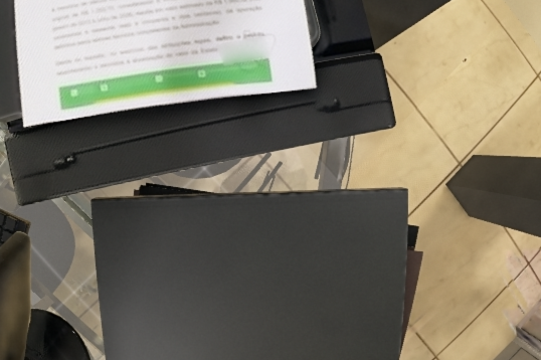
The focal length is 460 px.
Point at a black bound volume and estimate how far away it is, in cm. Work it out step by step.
Location: (303, 268)
Endpoints: (98, 301), (405, 291)
Size in the image = √((405 - 98)² + (301 - 291)²) = 307 px
Actual size ≈ 30.3 cm
Depth = focal length × actual size / size in the image = 460 × 30.3 / 307 = 45.4 cm
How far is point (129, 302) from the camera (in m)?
0.433
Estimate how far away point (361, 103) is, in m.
0.319
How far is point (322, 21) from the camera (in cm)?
32.3
